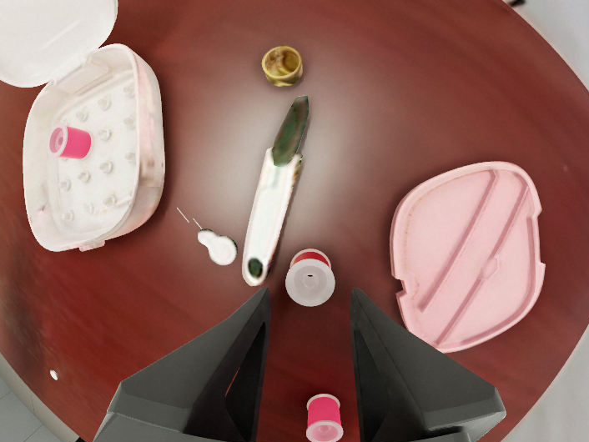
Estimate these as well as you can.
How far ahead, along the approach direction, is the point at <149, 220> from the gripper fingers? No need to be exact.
The along-axis distance from the fingertips to the point at <149, 220> works out to 0.05m.
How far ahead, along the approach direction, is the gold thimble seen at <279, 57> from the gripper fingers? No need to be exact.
The along-axis distance from the fingertips to the gold thimble seen at <279, 57> works out to 0.08m.
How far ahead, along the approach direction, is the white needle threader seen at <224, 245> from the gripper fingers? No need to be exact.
The along-axis distance from the fingertips to the white needle threader seen at <224, 245> works out to 0.04m.
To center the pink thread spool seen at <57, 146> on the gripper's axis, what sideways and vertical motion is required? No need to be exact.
The alignment correction needed for the pink thread spool seen at <57, 146> in the end effector's frame is 0.16m to the left and 0.07m up.
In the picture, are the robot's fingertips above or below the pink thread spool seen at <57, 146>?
In the picture, the robot's fingertips are below the pink thread spool seen at <57, 146>.
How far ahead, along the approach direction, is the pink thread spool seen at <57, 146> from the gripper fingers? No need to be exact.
The along-axis distance from the fingertips to the pink thread spool seen at <57, 146> works out to 0.04m.
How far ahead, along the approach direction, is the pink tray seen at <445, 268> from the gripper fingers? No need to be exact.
The along-axis distance from the fingertips to the pink tray seen at <445, 268> works out to 0.03m.
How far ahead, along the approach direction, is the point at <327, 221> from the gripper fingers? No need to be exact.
The along-axis distance from the fingertips to the point at <327, 221> works out to 0.05m.
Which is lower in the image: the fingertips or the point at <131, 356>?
The point at <131, 356> is lower in the image.
